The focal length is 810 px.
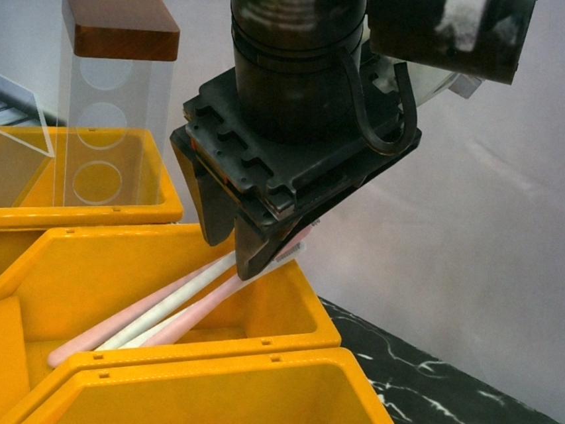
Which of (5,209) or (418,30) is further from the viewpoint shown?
(5,209)

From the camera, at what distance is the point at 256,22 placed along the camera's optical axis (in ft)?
1.05

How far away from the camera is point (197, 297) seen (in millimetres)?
524

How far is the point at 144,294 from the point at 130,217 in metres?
0.05

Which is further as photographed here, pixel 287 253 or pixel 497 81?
pixel 287 253

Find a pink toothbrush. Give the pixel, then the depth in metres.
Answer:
(169, 330), 0.448 metres

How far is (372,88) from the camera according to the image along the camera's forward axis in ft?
1.30

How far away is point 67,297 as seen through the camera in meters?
0.49

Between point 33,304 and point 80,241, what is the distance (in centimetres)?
5.1

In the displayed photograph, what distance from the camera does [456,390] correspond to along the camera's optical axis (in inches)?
21.19

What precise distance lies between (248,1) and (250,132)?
8.0cm

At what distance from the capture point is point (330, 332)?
0.44 metres

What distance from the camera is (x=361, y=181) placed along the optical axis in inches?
16.05

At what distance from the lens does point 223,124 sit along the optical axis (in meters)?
0.38

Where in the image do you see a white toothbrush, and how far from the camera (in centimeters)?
(170, 303), 47.4 centimeters

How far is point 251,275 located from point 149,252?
8.0cm

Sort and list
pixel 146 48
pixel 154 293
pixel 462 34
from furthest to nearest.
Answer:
1. pixel 154 293
2. pixel 146 48
3. pixel 462 34

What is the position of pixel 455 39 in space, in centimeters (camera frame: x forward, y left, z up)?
(29.3, -6.2, 6.2)

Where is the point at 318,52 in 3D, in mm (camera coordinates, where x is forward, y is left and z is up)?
(328, -15, 64)
